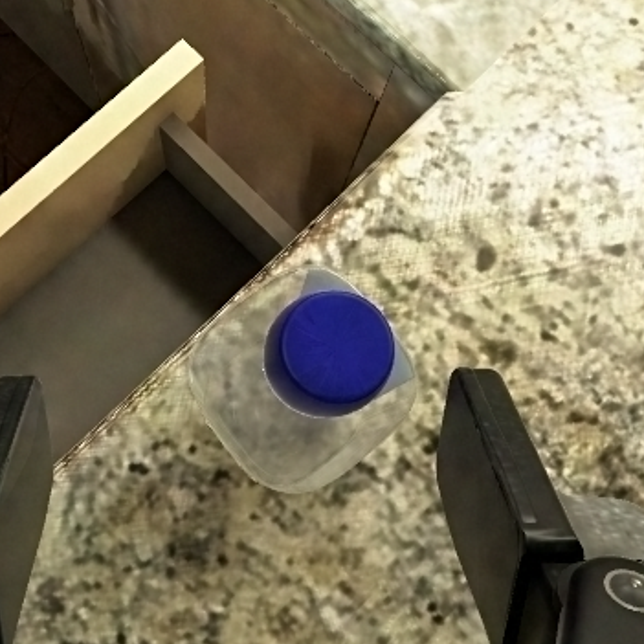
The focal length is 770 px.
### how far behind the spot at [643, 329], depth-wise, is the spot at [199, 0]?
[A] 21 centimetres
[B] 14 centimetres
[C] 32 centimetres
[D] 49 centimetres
A

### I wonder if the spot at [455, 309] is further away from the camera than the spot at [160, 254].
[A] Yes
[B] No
B

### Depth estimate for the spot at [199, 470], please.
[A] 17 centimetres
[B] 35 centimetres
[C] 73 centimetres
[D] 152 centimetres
B

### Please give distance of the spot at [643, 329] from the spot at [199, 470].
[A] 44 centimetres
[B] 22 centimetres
B

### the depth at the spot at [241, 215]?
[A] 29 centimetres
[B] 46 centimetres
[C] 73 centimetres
B

